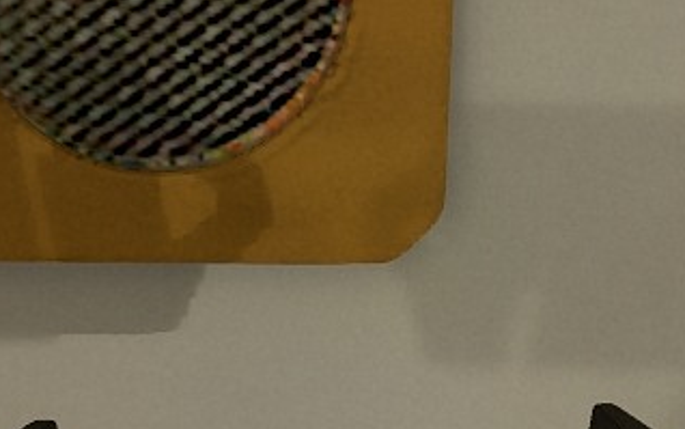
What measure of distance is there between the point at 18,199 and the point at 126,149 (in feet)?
0.099

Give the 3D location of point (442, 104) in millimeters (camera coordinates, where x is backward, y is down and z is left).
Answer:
(-187, -27, -25)

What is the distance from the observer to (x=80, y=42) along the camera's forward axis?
0.614ft

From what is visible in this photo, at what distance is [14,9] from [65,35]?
0.044ft

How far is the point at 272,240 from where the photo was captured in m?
0.197

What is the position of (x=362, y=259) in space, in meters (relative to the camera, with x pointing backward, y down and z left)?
(-0.198, 0.012, -0.005)

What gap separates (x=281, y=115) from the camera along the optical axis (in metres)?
0.191

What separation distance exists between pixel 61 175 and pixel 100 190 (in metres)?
0.010

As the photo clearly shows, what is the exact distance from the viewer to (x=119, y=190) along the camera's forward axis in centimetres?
19.4

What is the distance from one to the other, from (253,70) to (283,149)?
0.021 meters

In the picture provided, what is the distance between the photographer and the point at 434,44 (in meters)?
0.183

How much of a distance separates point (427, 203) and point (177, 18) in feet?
0.254

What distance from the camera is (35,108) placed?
19.2 cm

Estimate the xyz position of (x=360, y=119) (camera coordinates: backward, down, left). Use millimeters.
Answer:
(-188, -24, -5)

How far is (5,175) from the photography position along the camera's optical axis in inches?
7.60

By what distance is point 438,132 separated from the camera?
189 millimetres

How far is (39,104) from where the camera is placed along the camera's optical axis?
0.628 ft
